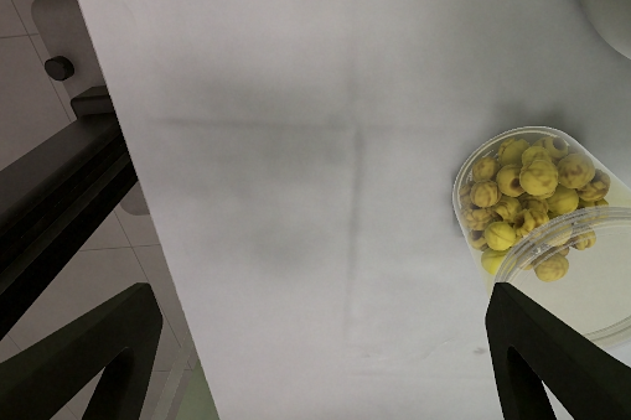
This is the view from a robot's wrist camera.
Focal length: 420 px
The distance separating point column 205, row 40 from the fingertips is 8.7 inches.
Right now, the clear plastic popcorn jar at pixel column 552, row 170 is 7.3 inches from the gripper tips.
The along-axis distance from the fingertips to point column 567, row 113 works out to 8.0 inches.
